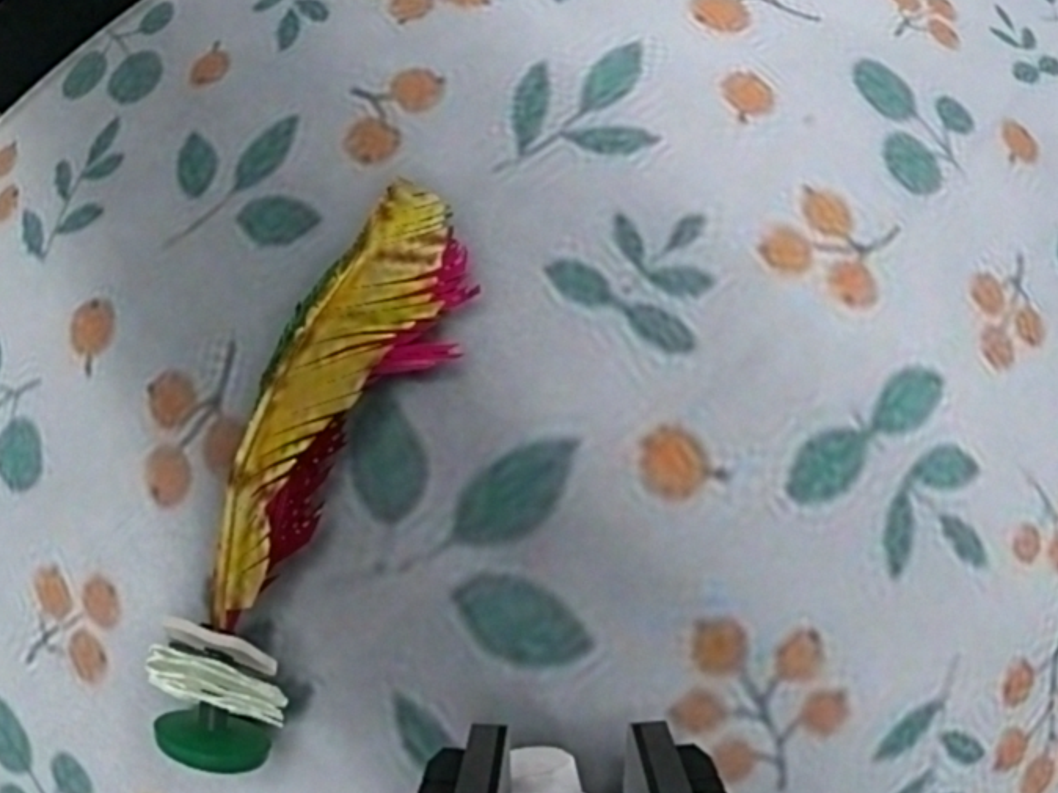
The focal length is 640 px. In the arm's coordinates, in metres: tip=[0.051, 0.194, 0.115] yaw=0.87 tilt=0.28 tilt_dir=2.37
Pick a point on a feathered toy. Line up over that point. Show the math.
Feathered toy: pixel (215, 737)
Going straight down, the gripper lands at: (554, 678)
Offset right in the picture ~ -0.099 m
Offset up in the picture ~ -0.022 m
Picture right, in the arm's axes = (cos(yaw), sin(yaw)) = (cos(0.87), sin(0.87)) = (0.645, 0.764)
Picture up, in the arm's axes = (-sin(yaw), cos(yaw)) = (-0.764, 0.645)
Move = offset right * picture right + offset up * picture up = -0.099 * (0.645, 0.764) + (-0.022) * (-0.764, 0.645) = (-0.047, -0.090) m
New position = tip + move = (0.051, 0.194) + (-0.047, -0.090) = (0.004, 0.104) m
Distance to move = sqrt((-0.047)**2 + (-0.090)**2) = 0.102 m
Lined up already (within 0.02 m)? 0.102 >= 0.02, so no
